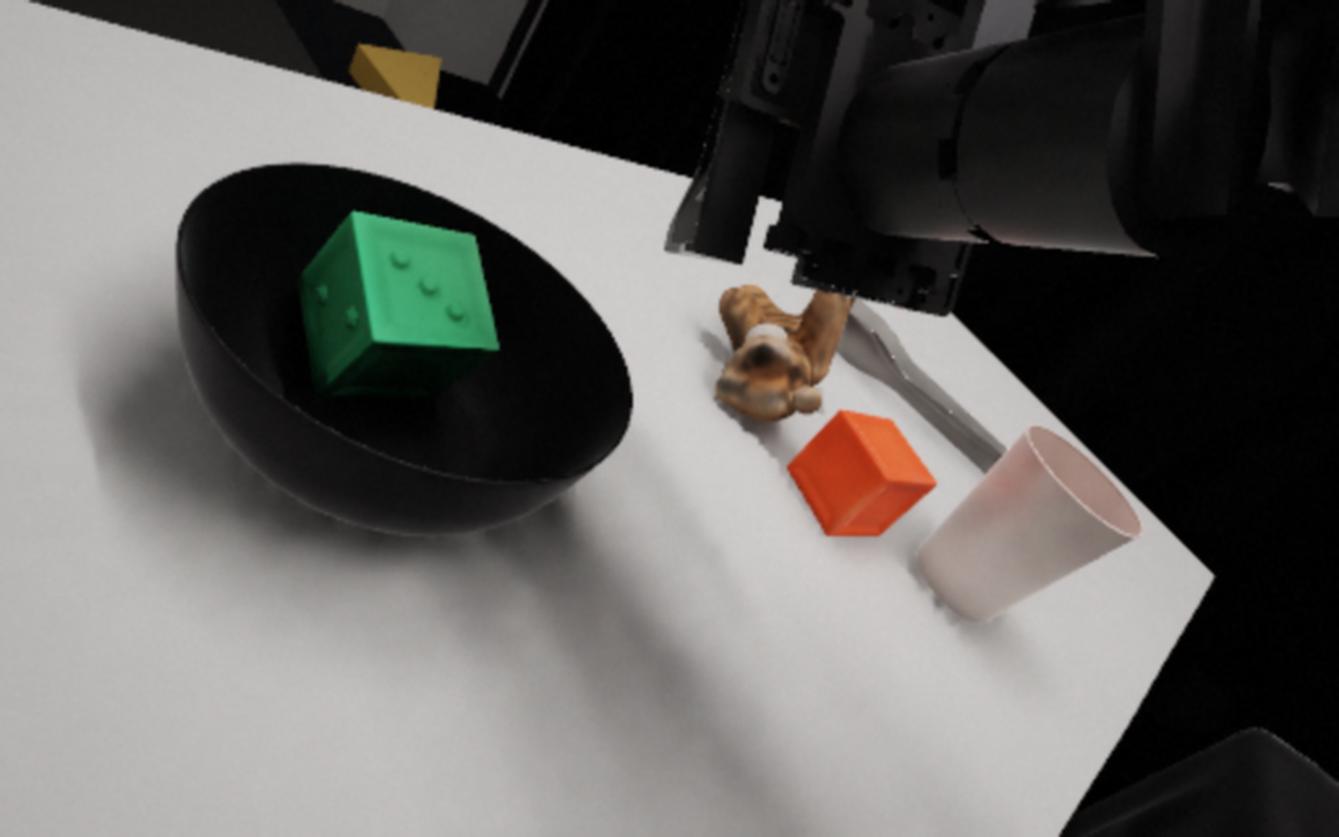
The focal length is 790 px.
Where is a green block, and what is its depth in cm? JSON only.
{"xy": [396, 315], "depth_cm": 29.7}
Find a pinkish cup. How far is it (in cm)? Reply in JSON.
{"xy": [1086, 513], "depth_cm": 42.9}
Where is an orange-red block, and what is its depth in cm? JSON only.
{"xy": [861, 493], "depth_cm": 45.7}
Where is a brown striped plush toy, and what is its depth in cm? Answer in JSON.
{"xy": [783, 359], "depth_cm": 49.7}
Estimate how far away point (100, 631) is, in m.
0.224
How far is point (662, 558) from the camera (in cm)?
37.9
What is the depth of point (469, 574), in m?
0.309
